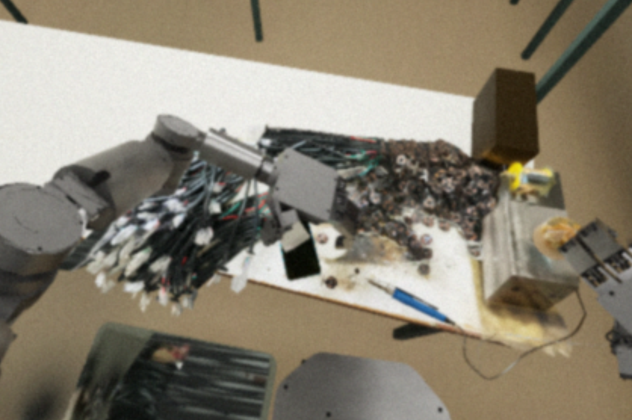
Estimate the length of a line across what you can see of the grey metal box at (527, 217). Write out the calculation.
Real span: about 27.1 cm
Endpoints: (525, 167), (532, 309)
Span in the image = sqrt((532 - 525)^2 + (309 - 167)^2) = 142 px
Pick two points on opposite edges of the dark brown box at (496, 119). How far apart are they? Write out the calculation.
Real span: about 14.7 cm
Endpoints: (471, 119), (537, 119)
Span in the image = 537 - 471 = 66 px
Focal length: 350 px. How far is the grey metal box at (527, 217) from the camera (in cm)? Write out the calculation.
Depth = focal length * real span / span in the image = 350 * 27.1 / 142 = 66.8 cm
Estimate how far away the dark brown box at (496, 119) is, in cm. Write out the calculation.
Depth = focal length * real span / span in the image = 350 * 14.7 / 66 = 78.0 cm
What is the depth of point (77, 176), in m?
0.344
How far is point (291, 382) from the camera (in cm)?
106.1
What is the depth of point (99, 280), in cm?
67.5
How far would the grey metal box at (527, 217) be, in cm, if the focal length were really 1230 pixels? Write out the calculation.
Depth = focal length * real span / span in the image = 1230 * 27.1 / 142 = 234.7 cm
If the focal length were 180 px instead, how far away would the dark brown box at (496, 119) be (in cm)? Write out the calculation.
Depth = focal length * real span / span in the image = 180 * 14.7 / 66 = 40.1 cm
